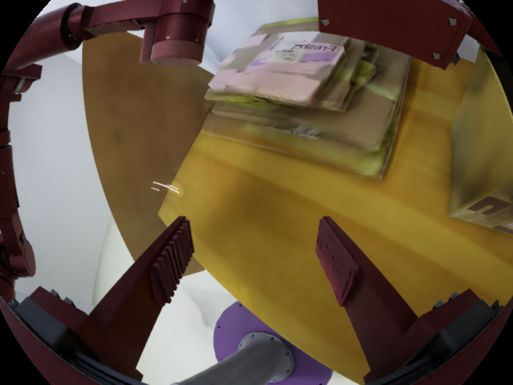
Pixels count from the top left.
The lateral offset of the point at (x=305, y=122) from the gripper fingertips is seven centimetres to the right.
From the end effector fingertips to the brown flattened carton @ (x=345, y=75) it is twenty-six centimetres.
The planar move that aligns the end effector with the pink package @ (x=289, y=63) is five centimetres to the right and seventeen centimetres up.
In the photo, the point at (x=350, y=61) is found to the right of the gripper.
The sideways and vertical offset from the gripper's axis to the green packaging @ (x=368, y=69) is seventeen centimetres to the right and seventeen centimetres up.
